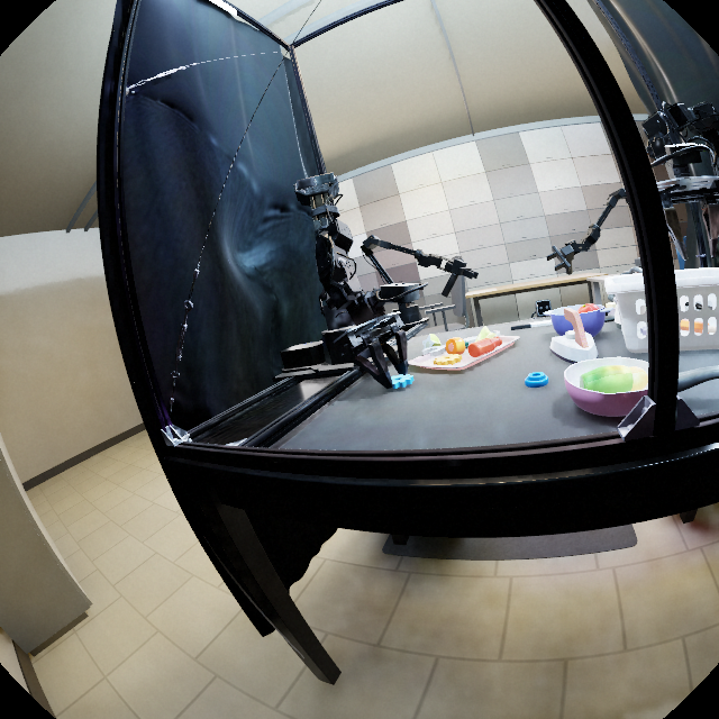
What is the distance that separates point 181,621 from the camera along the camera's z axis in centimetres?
78.4

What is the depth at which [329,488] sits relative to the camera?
0.957ft

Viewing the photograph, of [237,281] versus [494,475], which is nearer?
[494,475]

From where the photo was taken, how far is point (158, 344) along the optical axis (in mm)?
458

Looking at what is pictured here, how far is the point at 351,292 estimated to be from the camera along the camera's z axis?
50.8 cm

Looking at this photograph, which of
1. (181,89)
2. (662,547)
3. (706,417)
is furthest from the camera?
(662,547)

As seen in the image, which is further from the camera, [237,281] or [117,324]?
[237,281]

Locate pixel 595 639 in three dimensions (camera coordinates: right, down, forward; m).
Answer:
(0.613, 0.727, 0.448)

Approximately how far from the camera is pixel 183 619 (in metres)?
0.797

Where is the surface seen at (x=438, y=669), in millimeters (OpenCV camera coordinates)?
(206, 804, 550)

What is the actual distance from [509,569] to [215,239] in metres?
1.244

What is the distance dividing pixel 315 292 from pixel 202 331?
439mm

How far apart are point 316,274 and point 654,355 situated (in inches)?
34.27

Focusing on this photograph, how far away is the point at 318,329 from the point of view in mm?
966

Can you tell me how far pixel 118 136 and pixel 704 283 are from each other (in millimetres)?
917

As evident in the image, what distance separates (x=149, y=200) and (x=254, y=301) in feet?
1.159

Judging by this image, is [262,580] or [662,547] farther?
[662,547]

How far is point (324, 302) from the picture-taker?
38.33 inches

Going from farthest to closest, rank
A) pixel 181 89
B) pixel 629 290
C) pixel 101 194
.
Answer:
pixel 181 89 > pixel 101 194 > pixel 629 290

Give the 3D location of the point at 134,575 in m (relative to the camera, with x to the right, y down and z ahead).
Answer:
(-1.056, 1.013, 1.018)

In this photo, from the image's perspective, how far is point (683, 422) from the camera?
154 millimetres

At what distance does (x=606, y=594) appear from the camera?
56.4 cm

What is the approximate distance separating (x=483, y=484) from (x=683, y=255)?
46.1 centimetres
